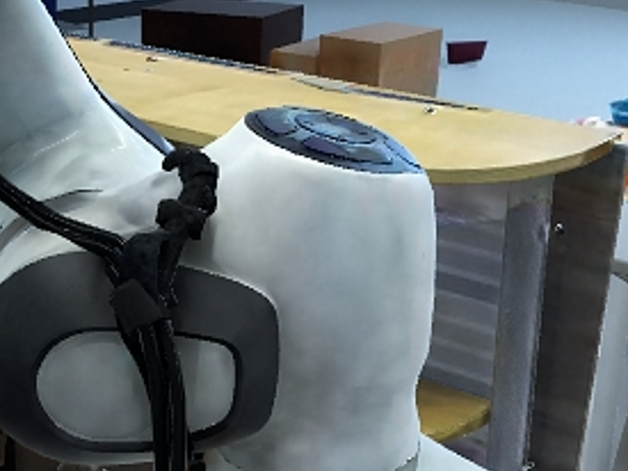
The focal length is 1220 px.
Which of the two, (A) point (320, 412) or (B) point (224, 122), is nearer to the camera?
(A) point (320, 412)

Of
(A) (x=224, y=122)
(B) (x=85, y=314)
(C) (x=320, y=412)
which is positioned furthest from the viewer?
(A) (x=224, y=122)

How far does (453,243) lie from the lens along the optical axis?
76.7cm

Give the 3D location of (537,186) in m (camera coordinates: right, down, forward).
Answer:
(0.127, -0.028, 0.699)

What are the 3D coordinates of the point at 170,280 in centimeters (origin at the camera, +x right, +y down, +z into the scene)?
(-4.8, 1.5, 41.0)

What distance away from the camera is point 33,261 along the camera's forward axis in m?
0.422

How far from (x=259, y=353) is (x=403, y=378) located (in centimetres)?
6.2

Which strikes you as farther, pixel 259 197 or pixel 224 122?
pixel 224 122

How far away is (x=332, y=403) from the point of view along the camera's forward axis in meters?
0.453

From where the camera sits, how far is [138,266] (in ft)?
1.319

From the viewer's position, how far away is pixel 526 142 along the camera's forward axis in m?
0.694

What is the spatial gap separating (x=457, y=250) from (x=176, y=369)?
1.294 feet

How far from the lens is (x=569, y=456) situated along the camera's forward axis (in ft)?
2.583

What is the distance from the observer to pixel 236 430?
0.439 meters

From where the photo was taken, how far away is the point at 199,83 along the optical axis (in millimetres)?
802

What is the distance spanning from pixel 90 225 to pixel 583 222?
39.8cm

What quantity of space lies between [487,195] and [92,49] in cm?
32.8

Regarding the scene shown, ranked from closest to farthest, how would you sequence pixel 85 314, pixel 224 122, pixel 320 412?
pixel 85 314 < pixel 320 412 < pixel 224 122

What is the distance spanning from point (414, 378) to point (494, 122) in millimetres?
301

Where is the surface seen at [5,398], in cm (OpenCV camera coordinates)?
(-10.8, 5.7, 42.6)

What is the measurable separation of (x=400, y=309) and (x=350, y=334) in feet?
0.070

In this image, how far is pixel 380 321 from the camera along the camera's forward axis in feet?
1.456
